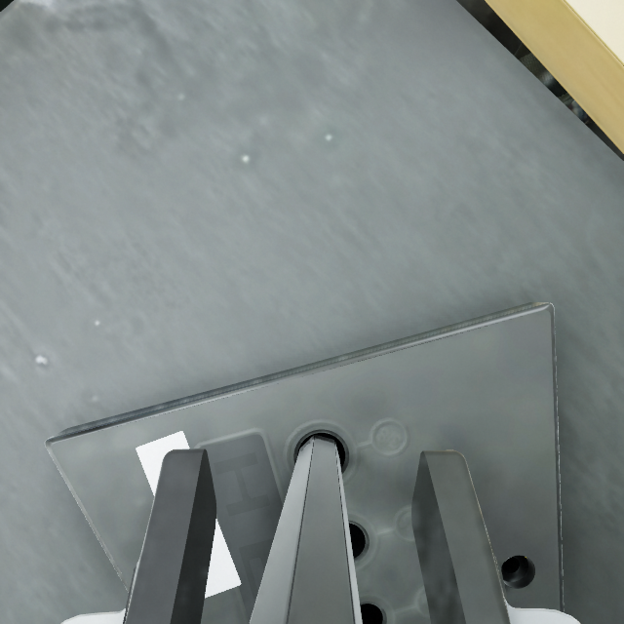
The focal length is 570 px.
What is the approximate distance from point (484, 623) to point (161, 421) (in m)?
0.087

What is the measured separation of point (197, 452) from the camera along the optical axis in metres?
0.098

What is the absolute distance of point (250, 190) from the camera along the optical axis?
0.626 feet

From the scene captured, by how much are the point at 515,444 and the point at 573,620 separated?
6.5cm

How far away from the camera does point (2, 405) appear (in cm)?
18.6

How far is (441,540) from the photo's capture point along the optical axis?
0.296ft

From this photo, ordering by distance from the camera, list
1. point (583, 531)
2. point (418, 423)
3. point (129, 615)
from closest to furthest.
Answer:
point (129, 615) < point (418, 423) < point (583, 531)

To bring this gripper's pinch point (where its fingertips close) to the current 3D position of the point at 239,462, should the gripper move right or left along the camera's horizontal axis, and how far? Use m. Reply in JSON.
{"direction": "left", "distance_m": 0.018}

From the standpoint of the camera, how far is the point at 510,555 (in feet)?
0.473

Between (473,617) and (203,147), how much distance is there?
0.161 m

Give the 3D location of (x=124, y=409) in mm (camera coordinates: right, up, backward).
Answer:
(-61, -31, -185)

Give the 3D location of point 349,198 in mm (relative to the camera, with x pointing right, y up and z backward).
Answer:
(12, 38, -190)

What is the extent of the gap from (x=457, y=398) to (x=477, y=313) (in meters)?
0.053

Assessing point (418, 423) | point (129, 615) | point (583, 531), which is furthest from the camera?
point (583, 531)

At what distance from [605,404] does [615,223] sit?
0.193 ft

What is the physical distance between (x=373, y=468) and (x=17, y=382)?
121mm

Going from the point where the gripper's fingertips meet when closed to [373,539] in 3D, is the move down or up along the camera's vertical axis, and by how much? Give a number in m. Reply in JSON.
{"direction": "down", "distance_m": 0.027}

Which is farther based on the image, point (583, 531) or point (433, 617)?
point (583, 531)

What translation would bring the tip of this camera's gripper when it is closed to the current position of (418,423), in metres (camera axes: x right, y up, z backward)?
(0.026, 0.003, -0.033)

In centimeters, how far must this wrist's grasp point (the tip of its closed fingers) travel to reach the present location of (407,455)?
4.2

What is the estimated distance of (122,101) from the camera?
0.194 meters

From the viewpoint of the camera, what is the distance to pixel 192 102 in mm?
194

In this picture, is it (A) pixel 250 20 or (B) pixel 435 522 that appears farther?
(A) pixel 250 20

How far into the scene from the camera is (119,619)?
0.080 meters

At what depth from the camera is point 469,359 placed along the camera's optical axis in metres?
0.140

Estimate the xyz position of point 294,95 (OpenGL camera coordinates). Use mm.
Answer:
(-6, 73, -193)

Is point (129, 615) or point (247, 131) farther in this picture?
point (247, 131)
